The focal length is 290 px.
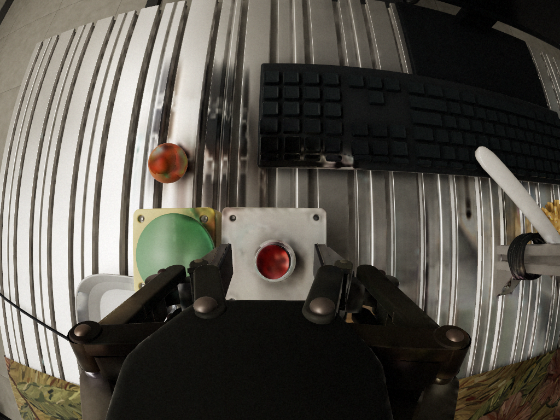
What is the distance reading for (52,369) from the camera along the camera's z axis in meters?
0.259

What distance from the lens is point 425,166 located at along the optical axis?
0.866 feet

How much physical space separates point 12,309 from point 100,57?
387mm

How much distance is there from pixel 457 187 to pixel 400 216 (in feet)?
0.273

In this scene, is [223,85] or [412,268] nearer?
[412,268]

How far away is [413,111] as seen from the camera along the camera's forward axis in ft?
0.871

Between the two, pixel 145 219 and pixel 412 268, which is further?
pixel 412 268

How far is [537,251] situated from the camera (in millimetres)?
203

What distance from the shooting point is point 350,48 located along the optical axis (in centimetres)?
29.8

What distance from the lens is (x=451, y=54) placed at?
11.37 inches

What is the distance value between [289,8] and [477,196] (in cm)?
33.4

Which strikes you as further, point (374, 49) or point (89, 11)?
point (89, 11)

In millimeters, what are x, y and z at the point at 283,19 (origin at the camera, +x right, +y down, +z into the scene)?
(4, -239, 303)

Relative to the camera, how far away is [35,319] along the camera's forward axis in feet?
0.853

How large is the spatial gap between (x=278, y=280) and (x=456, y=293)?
0.222 metres

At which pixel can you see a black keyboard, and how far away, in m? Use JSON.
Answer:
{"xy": [335, 104], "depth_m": 0.266}

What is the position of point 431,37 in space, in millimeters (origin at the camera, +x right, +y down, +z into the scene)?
(200, -227, 291)

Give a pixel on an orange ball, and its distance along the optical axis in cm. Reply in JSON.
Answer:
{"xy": [171, 162], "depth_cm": 24.7}

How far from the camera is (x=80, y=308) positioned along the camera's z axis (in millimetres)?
247
